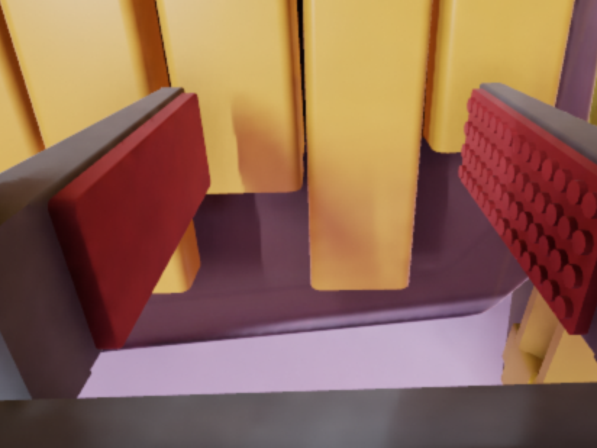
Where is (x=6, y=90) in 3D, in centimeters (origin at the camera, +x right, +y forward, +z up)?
(-7.5, 12.6, 3.4)

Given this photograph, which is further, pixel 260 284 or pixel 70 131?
pixel 260 284

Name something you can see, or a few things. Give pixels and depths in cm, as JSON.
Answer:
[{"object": "loose yellow post", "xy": [351, 48], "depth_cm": 11.6}]

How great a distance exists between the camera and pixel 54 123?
0.129 m

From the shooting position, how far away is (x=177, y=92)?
0.098 meters

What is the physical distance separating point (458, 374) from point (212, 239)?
0.918 feet

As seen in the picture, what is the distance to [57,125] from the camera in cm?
13.0

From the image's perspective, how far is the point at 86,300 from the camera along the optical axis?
0.058 metres

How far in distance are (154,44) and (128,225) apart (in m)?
0.081

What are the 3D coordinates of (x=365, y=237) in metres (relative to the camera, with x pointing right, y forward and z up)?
(0.021, 0.141, -0.004)

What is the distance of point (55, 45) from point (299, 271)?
117 millimetres

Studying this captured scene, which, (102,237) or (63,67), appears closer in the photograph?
(102,237)

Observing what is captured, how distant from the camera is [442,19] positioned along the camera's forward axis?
11.3 centimetres

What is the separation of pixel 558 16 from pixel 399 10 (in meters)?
0.040

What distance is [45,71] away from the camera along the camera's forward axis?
12.3 centimetres

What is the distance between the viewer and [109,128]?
74mm

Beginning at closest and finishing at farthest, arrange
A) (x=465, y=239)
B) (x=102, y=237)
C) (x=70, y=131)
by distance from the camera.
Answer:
(x=102, y=237)
(x=70, y=131)
(x=465, y=239)

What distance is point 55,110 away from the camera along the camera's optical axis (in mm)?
128
